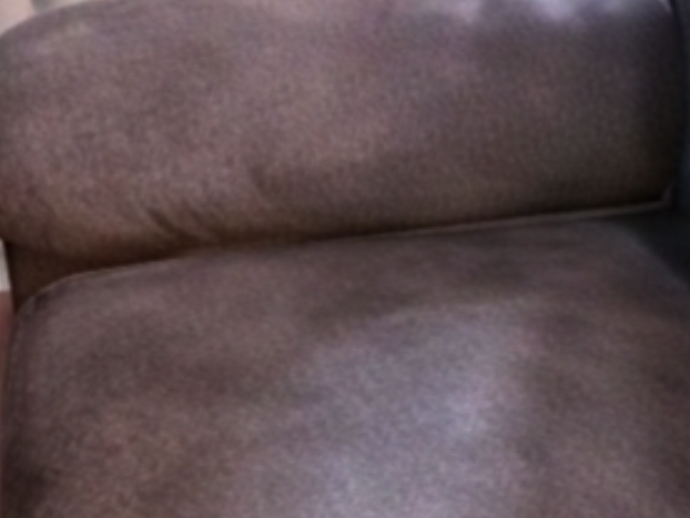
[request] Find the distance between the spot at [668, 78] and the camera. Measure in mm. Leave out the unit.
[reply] 914
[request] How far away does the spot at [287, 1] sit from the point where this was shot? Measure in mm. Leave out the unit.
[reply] 910
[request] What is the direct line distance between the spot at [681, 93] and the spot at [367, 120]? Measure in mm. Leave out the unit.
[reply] 241
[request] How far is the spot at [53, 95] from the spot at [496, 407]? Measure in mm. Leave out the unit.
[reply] 395
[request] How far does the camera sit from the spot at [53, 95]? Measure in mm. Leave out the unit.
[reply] 813
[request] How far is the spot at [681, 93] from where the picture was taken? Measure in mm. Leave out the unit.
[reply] 912
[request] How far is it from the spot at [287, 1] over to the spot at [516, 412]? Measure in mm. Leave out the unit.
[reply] 412
